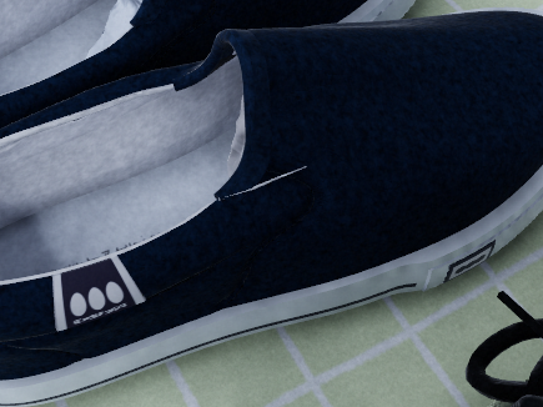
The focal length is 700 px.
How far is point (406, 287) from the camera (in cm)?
24.7
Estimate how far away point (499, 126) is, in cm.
23.3
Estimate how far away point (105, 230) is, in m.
0.250
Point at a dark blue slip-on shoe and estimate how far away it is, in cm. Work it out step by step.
Pixel: (366, 181)
Edges: (203, 59), (282, 325)
Apparent size = √((282 − 203)² + (325 − 59)²) = 277 px
Physical size ≈ 9.3 cm
Distance from the camera = focal length × physical size ÷ apparent size = 700 × 9.3 ÷ 277 = 23.5 cm
